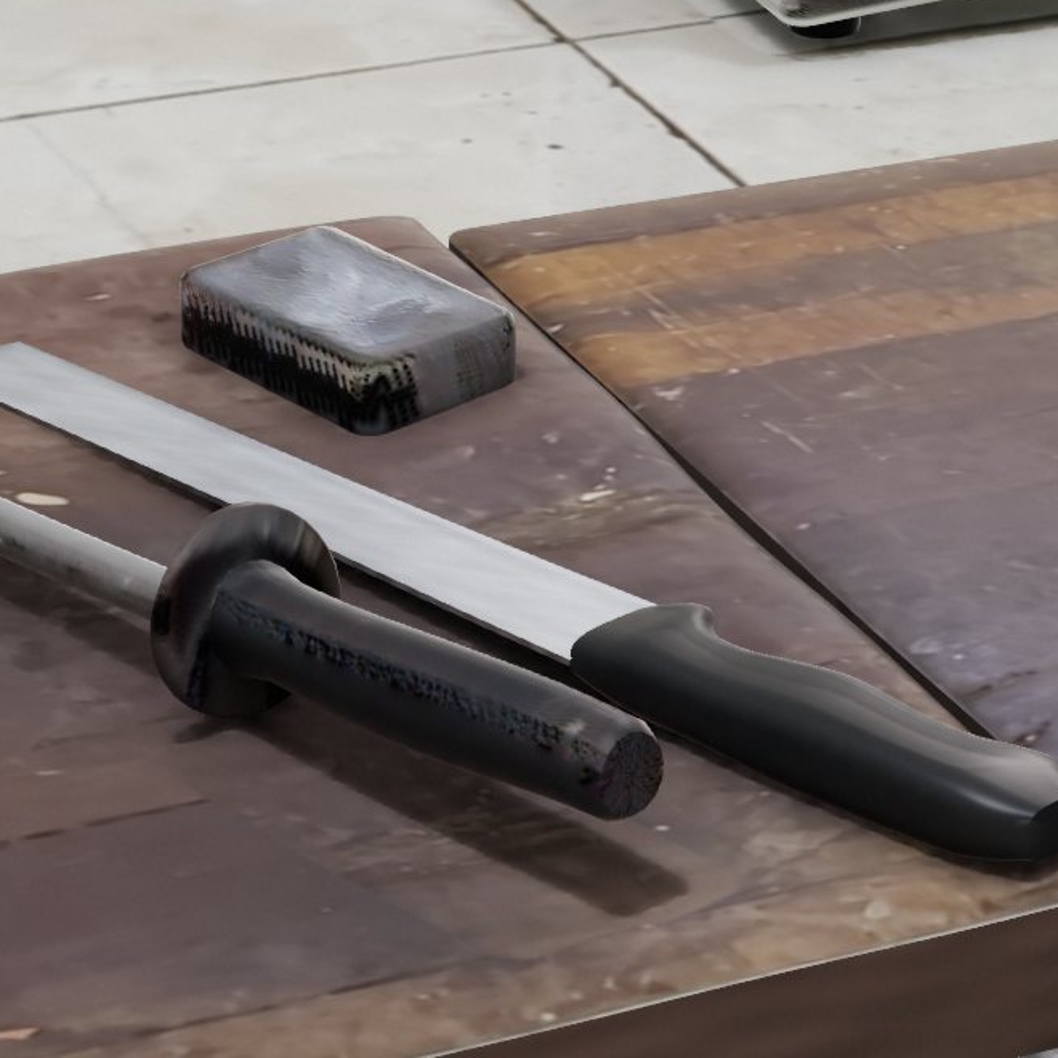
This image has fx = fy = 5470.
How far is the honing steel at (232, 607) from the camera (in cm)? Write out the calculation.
Physical size ≈ 4.7 cm
Edges: (204, 713), (261, 501)
Size in pixels = sqrt((261 - 204)^2 + (713 - 501)^2) = 220 px
Depth = focal length * physical size / size in pixels = 5470 * 4.7 / 220 = 116.9 cm
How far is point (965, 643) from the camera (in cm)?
120.9
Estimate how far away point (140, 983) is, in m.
1.07
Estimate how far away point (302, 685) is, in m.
1.14
